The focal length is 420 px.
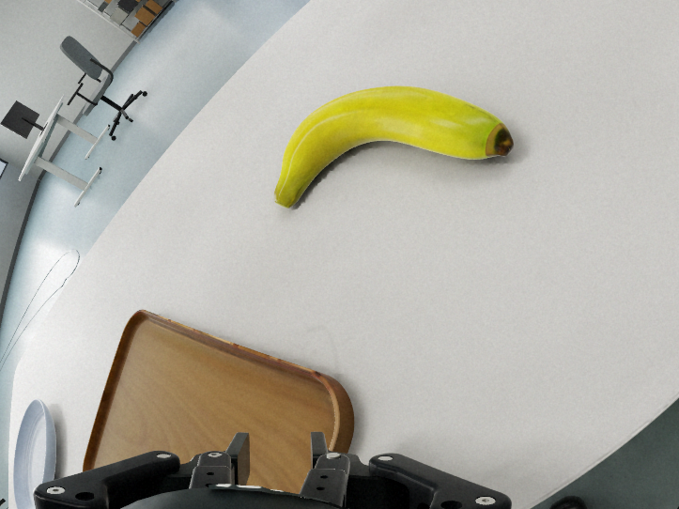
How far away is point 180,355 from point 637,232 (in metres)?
0.35

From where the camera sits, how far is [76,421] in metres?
0.44

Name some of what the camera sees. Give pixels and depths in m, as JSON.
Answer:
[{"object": "light blue plate", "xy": [39, 439], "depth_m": 0.486}, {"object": "yellow banana", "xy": [306, 148], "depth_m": 0.317}]

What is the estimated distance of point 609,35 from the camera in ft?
0.72

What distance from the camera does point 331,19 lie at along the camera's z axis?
1.477 ft

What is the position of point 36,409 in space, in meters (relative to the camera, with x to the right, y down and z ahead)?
(-0.481, 0.249, 0.506)

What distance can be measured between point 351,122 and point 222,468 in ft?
0.81

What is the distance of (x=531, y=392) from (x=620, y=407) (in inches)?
1.79

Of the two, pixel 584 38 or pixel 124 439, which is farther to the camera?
pixel 124 439

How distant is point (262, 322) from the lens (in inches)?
12.01

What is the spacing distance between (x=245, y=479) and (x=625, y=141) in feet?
0.86

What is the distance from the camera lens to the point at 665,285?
0.16 metres

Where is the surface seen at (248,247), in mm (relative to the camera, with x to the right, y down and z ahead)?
(-79, -6, 354)

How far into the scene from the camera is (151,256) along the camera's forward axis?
0.47 metres

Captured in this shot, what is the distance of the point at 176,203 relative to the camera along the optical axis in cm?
48.2

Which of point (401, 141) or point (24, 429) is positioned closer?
point (401, 141)

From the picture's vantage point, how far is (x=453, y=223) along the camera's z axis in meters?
0.24

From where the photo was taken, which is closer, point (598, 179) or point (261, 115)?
point (598, 179)
